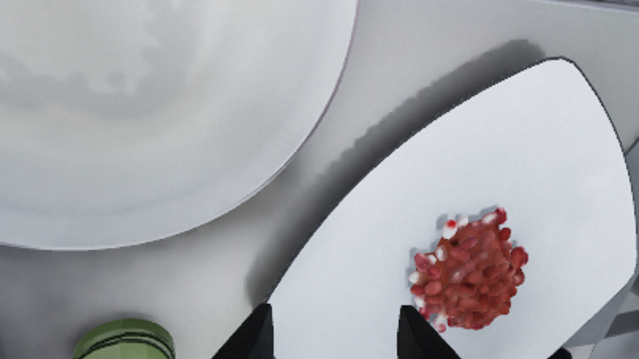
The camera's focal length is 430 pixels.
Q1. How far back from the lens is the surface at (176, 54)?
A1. 13.6 centimetres

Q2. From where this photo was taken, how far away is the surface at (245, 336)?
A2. 8.7 centimetres

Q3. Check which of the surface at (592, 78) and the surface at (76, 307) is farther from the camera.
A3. the surface at (592, 78)

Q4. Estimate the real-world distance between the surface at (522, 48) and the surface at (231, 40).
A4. 12.1 centimetres

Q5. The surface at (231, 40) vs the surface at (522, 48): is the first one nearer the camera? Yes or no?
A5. yes

